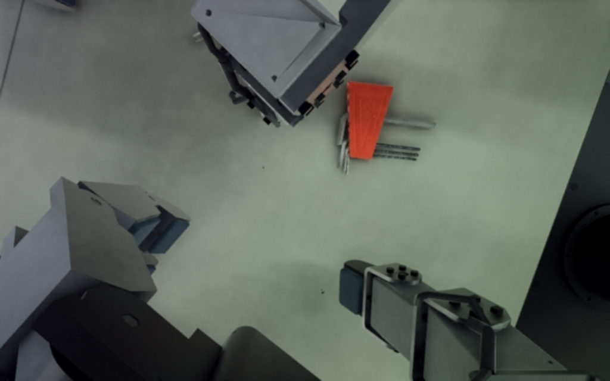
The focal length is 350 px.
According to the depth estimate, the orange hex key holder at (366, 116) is two hundred thirty-three millimetres from the camera.
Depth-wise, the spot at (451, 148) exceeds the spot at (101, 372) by one hundred eighty-five millimetres.
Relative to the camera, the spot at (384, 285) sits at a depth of one hundred sixty-six millimetres.
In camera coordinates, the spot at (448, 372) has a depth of one hundred twenty-one millimetres.
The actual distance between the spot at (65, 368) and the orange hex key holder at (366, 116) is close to two hundred seven millimetres.
